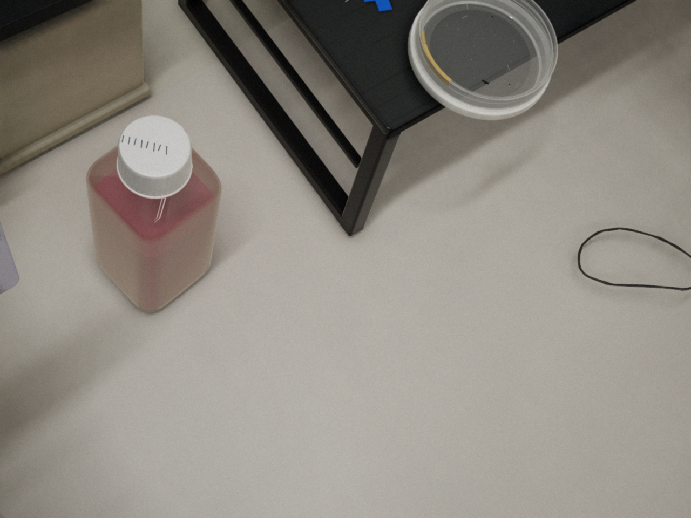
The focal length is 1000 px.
Tell me the distance between the camera and the petri dish lid at column 471, row 47. Round it. Reply in plain English.
From the lens, the petri dish lid at column 471, row 47 is about 61 cm away.
Find the depth of the black raised platform at column 367, row 62. Round it. Reply in plain English.
In this image, the depth of the black raised platform at column 367, row 62 is roughly 62 cm.
How far away does the white capped bottle at column 132, row 209 sit from the point where this was shot? Round it. Reply in plain English.
Relative to the camera, the white capped bottle at column 132, row 209 sits at a depth of 57 cm.
